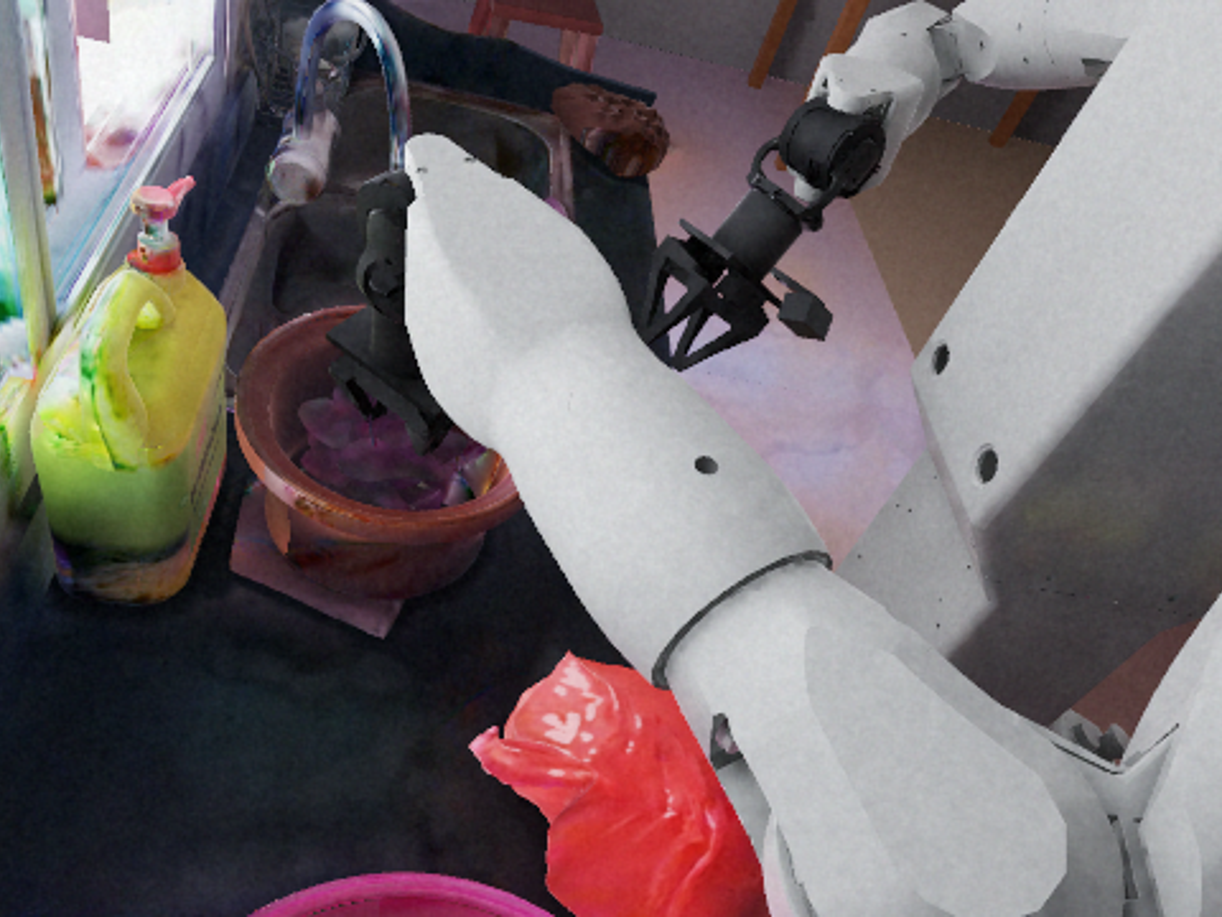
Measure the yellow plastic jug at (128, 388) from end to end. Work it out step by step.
Real span ≈ 27.0 cm
Edge pixels: (128, 254), (128, 605)
Span in the image = 605 - 254 = 351 px
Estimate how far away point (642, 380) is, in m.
0.45
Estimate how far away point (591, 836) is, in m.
0.67
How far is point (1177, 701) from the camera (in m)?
0.41
